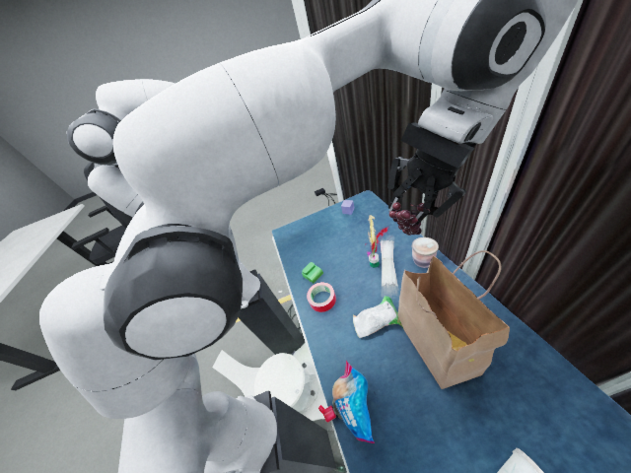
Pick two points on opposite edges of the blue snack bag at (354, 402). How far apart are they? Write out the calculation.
Real size ≈ 7.6 cm
Opposite edges: (335, 404), (366, 401)
Size in pixels = sqrt((366 - 335)^2 + (404 - 401)^2) = 31 px
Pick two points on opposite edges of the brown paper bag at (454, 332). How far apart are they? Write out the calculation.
Real size ≈ 28.3 cm
Opposite edges: (446, 268), (461, 382)
Size in pixels = sqrt((461 - 446)^2 + (382 - 268)^2) = 115 px
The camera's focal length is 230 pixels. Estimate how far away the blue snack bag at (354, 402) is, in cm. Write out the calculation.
Distance = focal length * real size / size in pixels = 230 * 7.6 / 31 = 56.4 cm
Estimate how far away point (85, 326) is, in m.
0.206
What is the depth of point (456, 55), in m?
0.226
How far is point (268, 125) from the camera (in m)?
0.170
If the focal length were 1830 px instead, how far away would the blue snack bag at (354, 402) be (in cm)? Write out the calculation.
Distance = focal length * real size / size in pixels = 1830 * 7.6 / 31 = 448.6 cm
